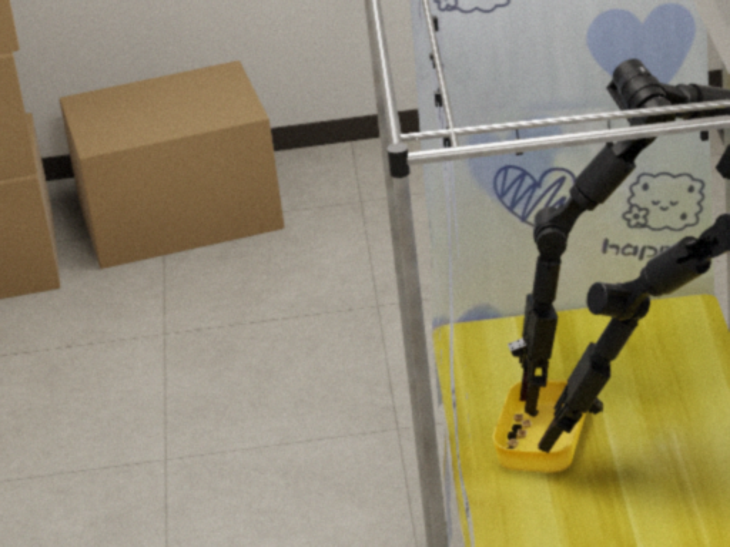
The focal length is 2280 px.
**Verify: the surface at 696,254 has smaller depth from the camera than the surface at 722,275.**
Yes

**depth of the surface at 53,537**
Around 561cm.

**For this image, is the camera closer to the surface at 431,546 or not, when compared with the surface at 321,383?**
Yes

